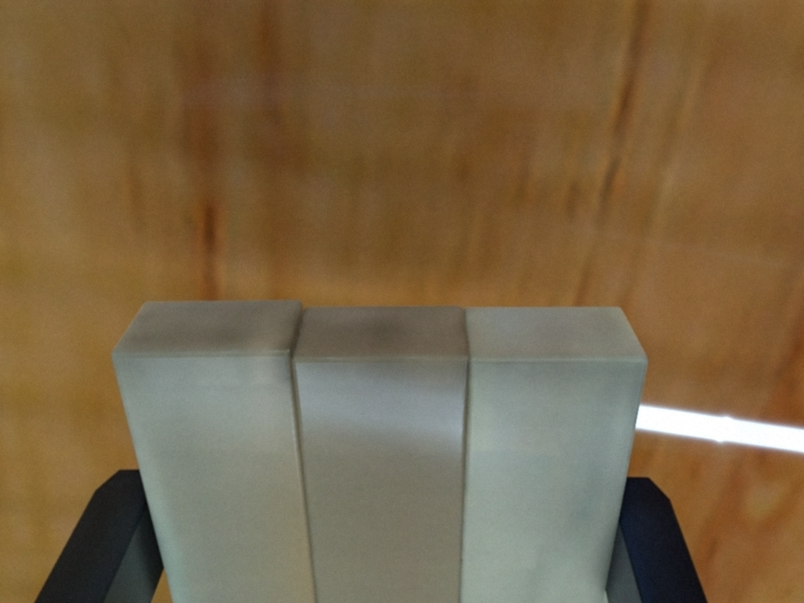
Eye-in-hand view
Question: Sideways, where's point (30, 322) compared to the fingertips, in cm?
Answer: left: 9.4cm

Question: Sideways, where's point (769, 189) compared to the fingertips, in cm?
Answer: right: 8.9cm

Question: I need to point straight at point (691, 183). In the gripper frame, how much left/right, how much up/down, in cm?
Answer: right: 7.0cm; up: 3.4cm

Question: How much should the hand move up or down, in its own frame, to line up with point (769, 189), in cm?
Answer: up: 3.2cm

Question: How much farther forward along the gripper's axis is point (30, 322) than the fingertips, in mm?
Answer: 70mm

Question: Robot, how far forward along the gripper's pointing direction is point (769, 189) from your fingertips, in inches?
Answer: 2.8in

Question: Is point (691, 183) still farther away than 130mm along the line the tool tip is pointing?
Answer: no

